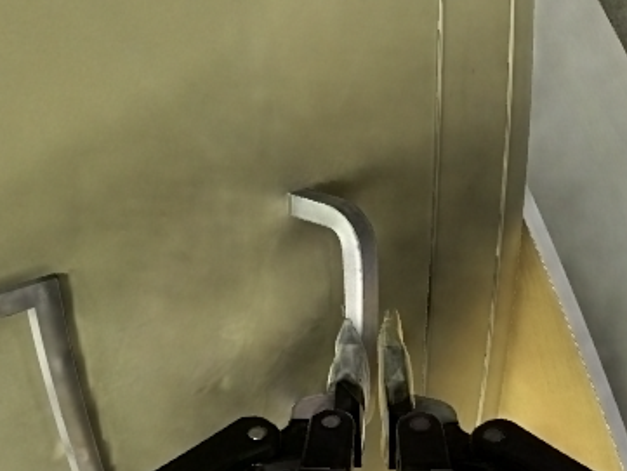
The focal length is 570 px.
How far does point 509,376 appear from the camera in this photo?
16.15 inches

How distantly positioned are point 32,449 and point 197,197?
0.086 metres

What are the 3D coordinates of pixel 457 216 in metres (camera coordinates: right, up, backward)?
(0.075, 0.009, -0.291)

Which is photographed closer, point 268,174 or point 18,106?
point 18,106

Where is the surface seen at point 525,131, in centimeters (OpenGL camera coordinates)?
(13.5, 6.5, -34.2)

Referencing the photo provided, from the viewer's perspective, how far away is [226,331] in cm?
18.2

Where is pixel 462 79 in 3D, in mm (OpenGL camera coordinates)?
(74, 77, -266)

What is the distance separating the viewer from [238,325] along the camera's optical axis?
18.6cm

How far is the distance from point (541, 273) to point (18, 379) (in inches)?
13.16

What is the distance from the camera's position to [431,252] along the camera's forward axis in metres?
0.279

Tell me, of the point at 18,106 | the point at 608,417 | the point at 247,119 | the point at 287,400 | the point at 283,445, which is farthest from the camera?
the point at 608,417

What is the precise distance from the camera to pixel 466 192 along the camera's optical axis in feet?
0.964

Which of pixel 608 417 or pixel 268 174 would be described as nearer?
pixel 268 174

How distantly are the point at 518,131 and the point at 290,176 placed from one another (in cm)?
20.2

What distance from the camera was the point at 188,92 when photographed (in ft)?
0.493

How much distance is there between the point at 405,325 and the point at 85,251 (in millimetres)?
172

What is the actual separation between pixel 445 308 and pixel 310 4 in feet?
0.615

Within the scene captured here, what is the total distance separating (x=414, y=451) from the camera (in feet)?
0.426

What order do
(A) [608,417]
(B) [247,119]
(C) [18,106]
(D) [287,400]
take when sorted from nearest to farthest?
(C) [18,106]
(B) [247,119]
(D) [287,400]
(A) [608,417]

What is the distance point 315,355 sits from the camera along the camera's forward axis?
221mm

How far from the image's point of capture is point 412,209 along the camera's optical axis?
0.830 feet

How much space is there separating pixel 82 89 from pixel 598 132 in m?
0.645

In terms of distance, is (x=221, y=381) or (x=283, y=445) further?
(x=221, y=381)
